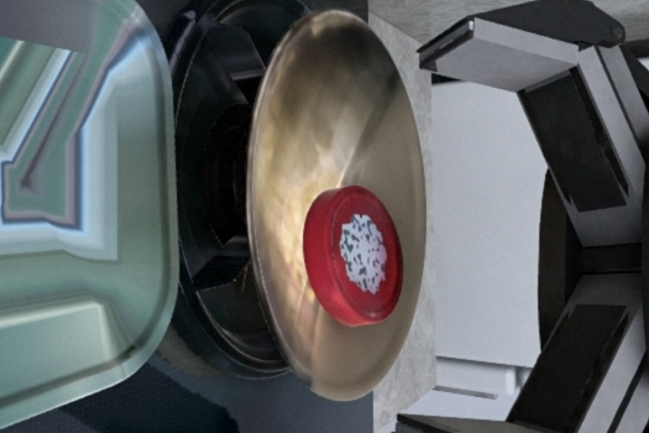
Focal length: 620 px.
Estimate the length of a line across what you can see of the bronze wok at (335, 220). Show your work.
Physical size ≈ 20.3 cm
Opposite edges: (335, 7), (335, 400)
Size in the image = 400 − 7 = 393 px
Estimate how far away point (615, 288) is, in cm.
19.1
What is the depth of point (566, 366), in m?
0.184
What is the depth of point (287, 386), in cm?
36.1
